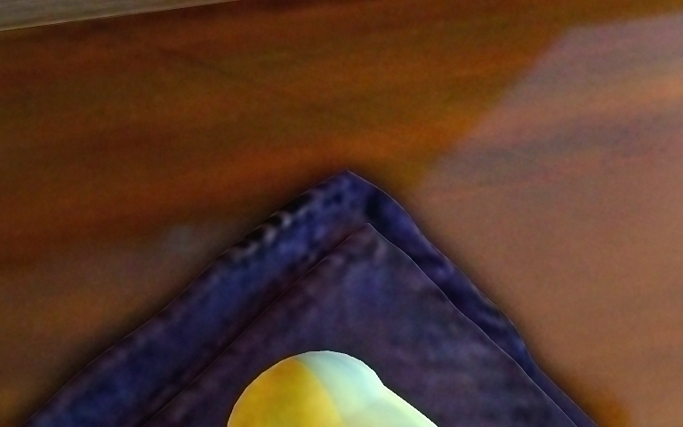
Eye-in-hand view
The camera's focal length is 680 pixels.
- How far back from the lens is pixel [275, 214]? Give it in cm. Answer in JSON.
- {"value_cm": 10.8}
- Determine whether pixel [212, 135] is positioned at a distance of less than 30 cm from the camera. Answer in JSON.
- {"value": true}
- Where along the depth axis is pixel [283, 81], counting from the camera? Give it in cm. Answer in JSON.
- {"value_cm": 11.8}
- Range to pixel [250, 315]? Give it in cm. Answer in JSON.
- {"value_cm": 10.6}
